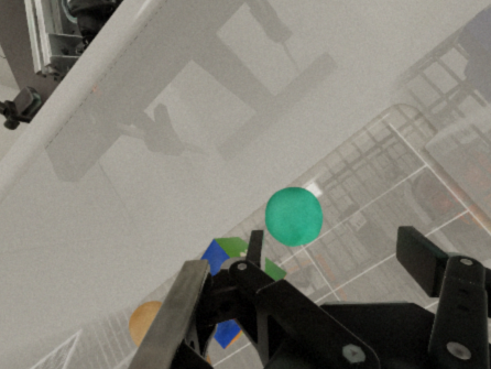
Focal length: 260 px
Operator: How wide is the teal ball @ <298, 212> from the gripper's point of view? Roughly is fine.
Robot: 0.06 m
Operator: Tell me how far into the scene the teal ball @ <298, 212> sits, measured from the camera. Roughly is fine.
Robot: 0.26 m
